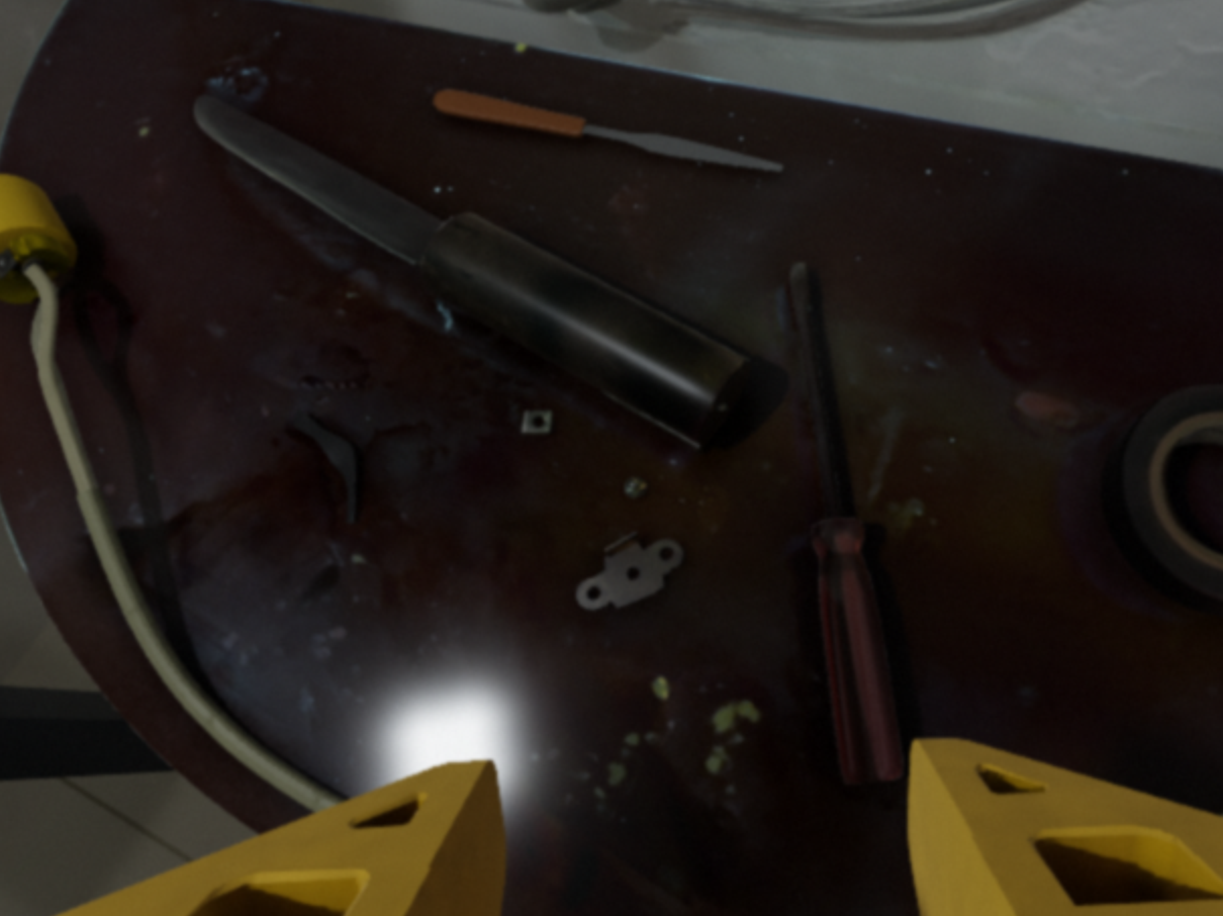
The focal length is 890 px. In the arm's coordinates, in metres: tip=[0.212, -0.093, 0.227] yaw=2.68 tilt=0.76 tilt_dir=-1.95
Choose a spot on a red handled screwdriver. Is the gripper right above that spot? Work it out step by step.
Red handled screwdriver: pixel (839, 555)
Going straight down, the gripper lands at: (758, 751)
Gap right in the image ≈ 0.026 m
Gap up in the image ≈ 0.049 m
Image right, in the arm's axes = (cos(yaw), sin(yaw)) = (cos(2.68), sin(2.68)) = (-0.895, 0.445)
Image up, in the arm's axes = (-sin(yaw), cos(yaw)) = (-0.445, -0.895)
Move = gap right · image right + gap up · image up = 0.026 · (-0.895, 0.445) + 0.049 · (-0.445, -0.895) = (-0.045, -0.032) m
Goal = tip + move = (0.212, -0.093) + (-0.045, -0.032) = (0.167, -0.125) m
Length of the move = √((-0.045)² + (-0.032)²) = 0.055 m
Lined up (within 0.02 m)? 0.055 ≥ 0.02, so no
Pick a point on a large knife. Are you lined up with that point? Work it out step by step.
Large knife: pixel (449, 265)
Going straight down, the gripper lands at: (758, 751)
Gap right in the image ≈ -0.088 m
Gap up in the image ≈ 0.142 m
Image right, in the arm's axes = (cos(yaw), sin(yaw)) = (cos(2.68), sin(2.68)) = (-0.895, 0.445)
Image up, in the arm's axes = (-sin(yaw), cos(yaw)) = (-0.445, -0.895)
Move = gap right · image right + gap up · image up = -0.088 · (-0.895, 0.445) + 0.142 · (-0.445, -0.895) = (0.016, -0.166) m
Goal = tip + move = (0.212, -0.093) + (0.016, -0.166) = (0.228, -0.259) m
Length of the move = √(0.016² + (-0.166)²) = 0.167 m
Lined up (within 0.02 m)? 0.167 ≥ 0.02, so no
